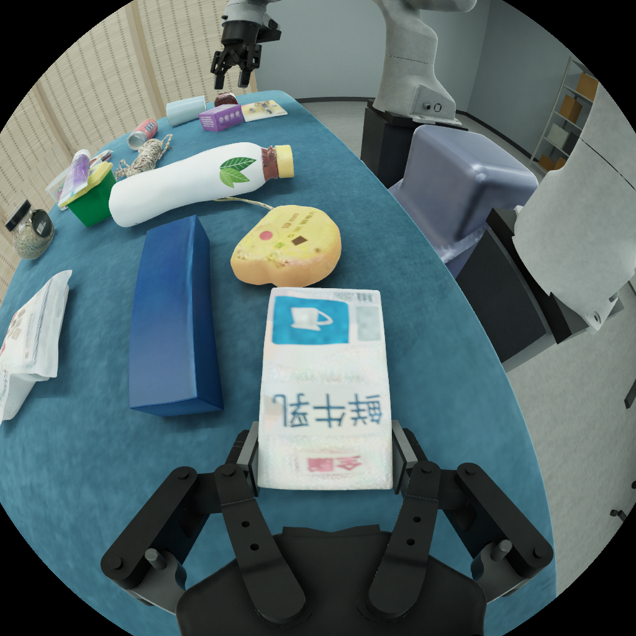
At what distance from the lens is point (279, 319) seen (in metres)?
0.14

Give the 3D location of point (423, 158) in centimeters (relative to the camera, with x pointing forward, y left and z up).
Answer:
(38.0, -19.7, 29.7)

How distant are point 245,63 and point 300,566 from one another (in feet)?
2.17

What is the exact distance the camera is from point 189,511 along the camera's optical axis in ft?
0.24

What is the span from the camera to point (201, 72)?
0.64m

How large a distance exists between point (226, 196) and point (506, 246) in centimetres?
32.4

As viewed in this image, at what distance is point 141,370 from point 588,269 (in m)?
0.36

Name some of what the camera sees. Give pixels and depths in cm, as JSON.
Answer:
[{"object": "jar", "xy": [47, 233], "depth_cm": 25.1}, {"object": "purple toothpaste tube", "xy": [71, 189], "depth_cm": 17.7}, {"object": "white snack bag", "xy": [46, 312], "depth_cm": 15.4}, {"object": "yellow tape measure", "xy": [298, 256], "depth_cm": 16.7}, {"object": "dark blue box", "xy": [168, 314], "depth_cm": 14.4}, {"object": "white bottle", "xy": [171, 185], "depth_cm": 21.1}]

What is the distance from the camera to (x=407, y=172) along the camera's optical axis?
44.7 cm

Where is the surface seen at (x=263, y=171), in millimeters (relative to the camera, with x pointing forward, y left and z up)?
(233, 58, 156)

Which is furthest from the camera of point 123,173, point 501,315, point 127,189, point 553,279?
point 123,173

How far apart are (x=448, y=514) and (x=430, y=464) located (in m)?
0.03

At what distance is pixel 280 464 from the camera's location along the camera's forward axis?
0.10 metres

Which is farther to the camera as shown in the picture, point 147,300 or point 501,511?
point 147,300

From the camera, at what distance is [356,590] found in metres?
0.04

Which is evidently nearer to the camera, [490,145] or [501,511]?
[501,511]

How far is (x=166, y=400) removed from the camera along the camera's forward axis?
0.384 ft

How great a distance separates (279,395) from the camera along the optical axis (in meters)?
0.12
